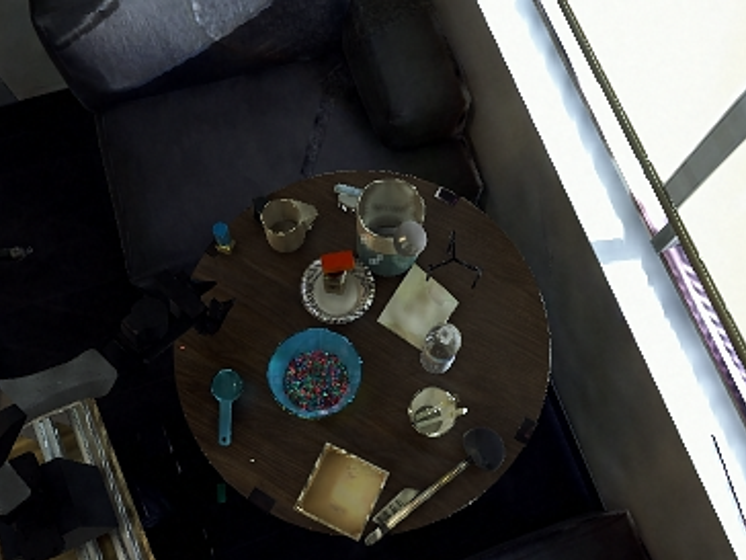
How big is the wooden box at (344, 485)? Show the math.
Actual size: about 13.8 cm
Edge pixels: (325, 525), (359, 457)
Size in pixels = sqrt((359 - 325)^2 + (525 - 457)^2) = 76 px
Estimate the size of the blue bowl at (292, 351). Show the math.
Actual size: about 17.4 cm
Edge pixels: (281, 406), (347, 340)
Size in pixels = sqrt((347 - 281)^2 + (406 - 340)^2) = 93 px
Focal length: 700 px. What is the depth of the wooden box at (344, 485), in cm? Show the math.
Distance from the camera = focal length * actual size / size in pixels = 700 * 13.8 / 76 = 127.1 cm
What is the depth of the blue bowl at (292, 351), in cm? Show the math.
Distance from the camera = focal length * actual size / size in pixels = 700 * 17.4 / 93 = 131.0 cm
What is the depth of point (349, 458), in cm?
134.4
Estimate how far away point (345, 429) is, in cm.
136.6
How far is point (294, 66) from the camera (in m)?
2.408
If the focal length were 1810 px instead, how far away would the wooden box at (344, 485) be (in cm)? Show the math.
Distance from the camera = focal length * actual size / size in pixels = 1810 * 13.8 / 76 = 328.7 cm
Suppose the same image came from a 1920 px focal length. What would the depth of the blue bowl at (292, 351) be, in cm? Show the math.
Distance from the camera = focal length * actual size / size in pixels = 1920 * 17.4 / 93 = 359.2 cm
